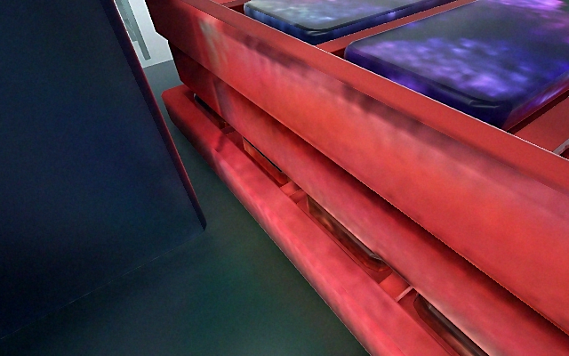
Estimate the camera's range to the spot at 396,59. 91 millimeters
Estimate the camera's range to the spot at 341,3. 132 millimeters
Estimate the camera's range to the spot at 138,201. 126 millimeters
Estimate the camera's range to the spot at 1,66. 77 millimeters
